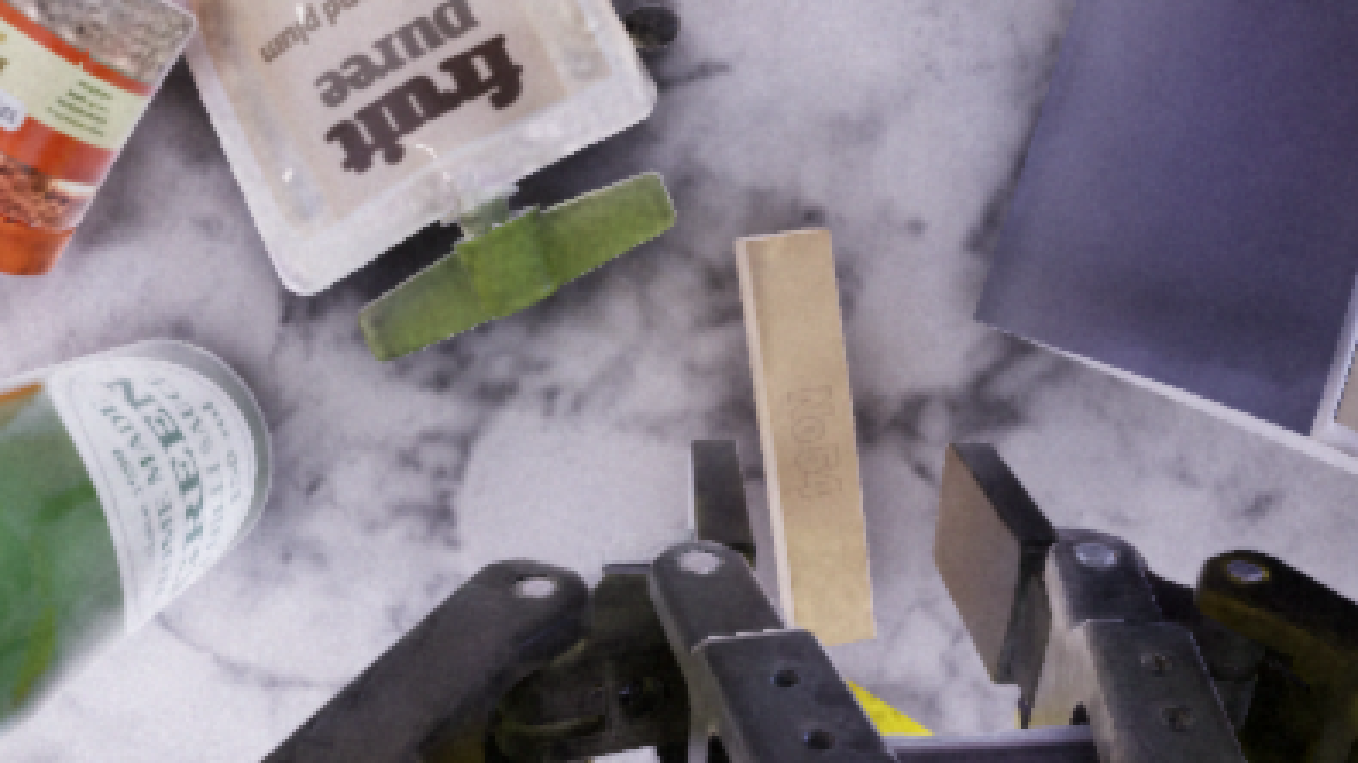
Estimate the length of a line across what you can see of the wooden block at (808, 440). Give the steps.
Physical size ≈ 7.5 cm
Opposite edges: (781, 234), (836, 645)
Size in pixels = sqrt((836 - 781)^2 + (645 - 234)^2) = 415 px
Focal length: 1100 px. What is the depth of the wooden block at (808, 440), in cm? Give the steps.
Distance = focal length * physical size / size in pixels = 1100 * 7.5 / 415 = 19.9 cm
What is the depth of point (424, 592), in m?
0.222
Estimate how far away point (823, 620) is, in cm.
19.7
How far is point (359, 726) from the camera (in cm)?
9.2
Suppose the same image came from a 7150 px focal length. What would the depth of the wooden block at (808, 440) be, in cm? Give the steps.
Distance = focal length * physical size / size in pixels = 7150 * 7.5 / 415 = 129.2 cm
